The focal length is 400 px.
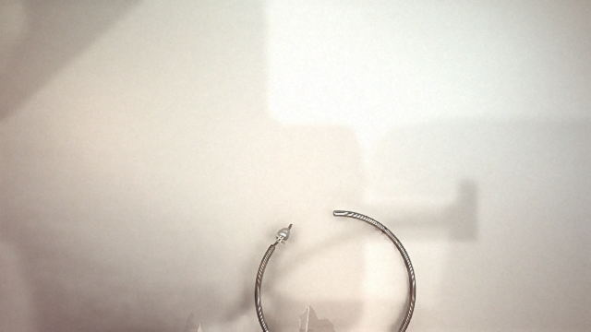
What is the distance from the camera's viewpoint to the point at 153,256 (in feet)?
0.437

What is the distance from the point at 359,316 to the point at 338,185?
4.6 centimetres

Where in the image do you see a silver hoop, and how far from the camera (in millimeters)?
(365, 219), 130 millimeters

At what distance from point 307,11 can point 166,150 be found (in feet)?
0.212

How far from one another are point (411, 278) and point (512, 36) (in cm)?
8.6

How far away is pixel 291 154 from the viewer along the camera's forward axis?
131 millimetres

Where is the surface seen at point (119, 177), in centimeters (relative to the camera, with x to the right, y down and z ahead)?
(-5.8, 0.4, 13.1)

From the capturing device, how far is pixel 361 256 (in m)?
0.134

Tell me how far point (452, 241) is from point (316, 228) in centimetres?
4.6

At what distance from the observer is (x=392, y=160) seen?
0.432 feet

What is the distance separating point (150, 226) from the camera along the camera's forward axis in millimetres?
132

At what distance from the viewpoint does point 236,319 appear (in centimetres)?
13.5

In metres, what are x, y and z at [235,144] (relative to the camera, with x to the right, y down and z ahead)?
(-0.020, -0.007, 0.131)

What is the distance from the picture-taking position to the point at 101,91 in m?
0.129

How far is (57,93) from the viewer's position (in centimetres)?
12.9
